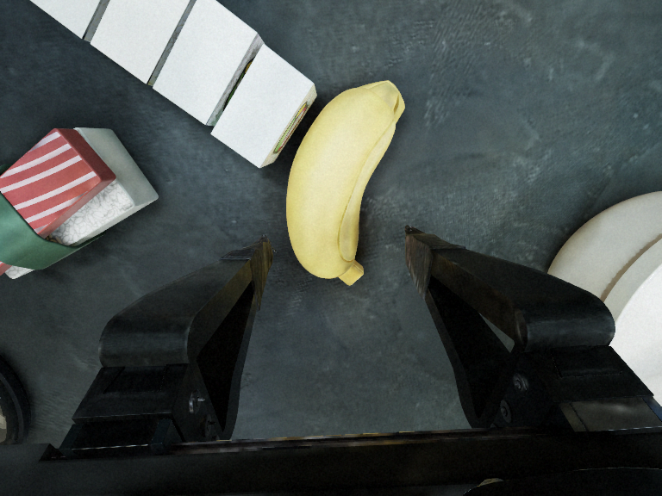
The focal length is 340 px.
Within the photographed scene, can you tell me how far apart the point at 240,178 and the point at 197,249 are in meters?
0.043

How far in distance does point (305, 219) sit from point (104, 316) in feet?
0.433

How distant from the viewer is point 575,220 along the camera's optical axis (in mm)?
170

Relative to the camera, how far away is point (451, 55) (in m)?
0.147

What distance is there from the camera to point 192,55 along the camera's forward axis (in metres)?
0.113

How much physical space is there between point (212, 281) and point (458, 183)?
0.123 metres

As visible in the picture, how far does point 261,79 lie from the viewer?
11.6 cm

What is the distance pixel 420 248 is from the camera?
0.126 metres

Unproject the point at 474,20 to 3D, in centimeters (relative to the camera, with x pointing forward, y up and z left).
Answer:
(14.3, 9.6, -6.0)

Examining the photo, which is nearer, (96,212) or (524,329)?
(524,329)

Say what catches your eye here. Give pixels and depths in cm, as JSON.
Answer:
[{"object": "yellow toy banana", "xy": [338, 176], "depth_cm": 12.9}, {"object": "white block", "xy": [272, 113], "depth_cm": 11.9}]

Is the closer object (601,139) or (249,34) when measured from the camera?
(249,34)

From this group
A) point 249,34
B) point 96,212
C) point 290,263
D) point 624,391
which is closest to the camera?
point 624,391

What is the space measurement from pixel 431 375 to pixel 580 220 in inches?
4.50

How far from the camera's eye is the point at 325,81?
15.0 cm

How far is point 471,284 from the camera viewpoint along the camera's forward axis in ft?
0.308

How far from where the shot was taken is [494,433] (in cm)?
6.6

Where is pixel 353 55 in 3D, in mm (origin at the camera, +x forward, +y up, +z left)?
(147, 83, -10)
